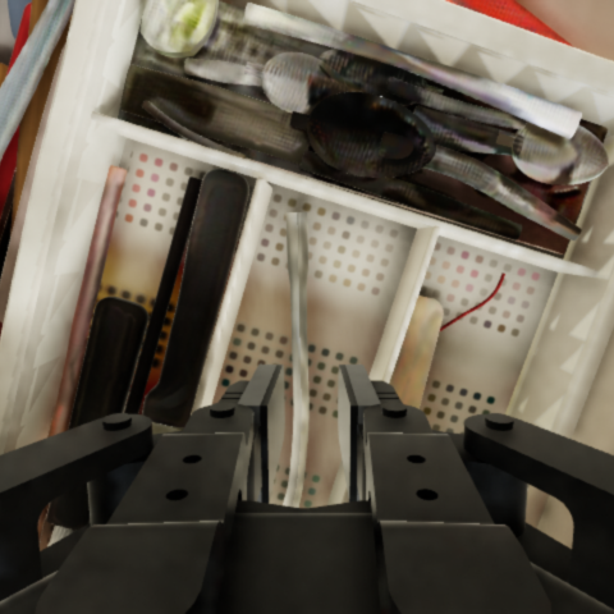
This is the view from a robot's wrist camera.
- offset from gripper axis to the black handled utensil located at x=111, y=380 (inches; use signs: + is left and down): (3.2, 0.4)
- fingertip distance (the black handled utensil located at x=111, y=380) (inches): 4.0
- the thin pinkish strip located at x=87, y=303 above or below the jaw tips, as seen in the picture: above
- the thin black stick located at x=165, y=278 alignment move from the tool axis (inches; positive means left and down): (2.3, -1.2)
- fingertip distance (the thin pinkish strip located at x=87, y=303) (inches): 4.4
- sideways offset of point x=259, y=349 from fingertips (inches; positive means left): 0.9
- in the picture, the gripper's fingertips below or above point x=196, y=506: above
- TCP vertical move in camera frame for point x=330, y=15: up
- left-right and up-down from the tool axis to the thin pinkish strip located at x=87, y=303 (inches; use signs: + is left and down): (3.5, -0.8)
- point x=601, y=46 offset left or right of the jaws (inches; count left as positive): -4.6
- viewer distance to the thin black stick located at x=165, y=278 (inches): 7.6
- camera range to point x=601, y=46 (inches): 7.7
